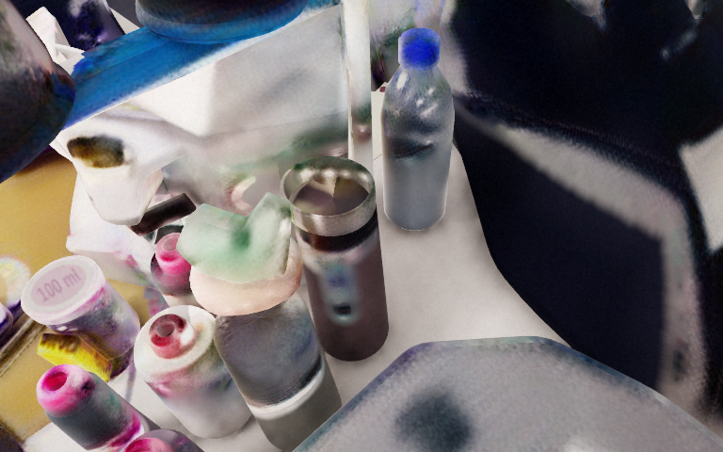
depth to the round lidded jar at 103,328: 403 mm.
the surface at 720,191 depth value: 436 mm.
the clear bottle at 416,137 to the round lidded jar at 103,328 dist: 298 mm.
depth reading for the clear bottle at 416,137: 410 mm.
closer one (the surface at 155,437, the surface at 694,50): The surface at 155,437.
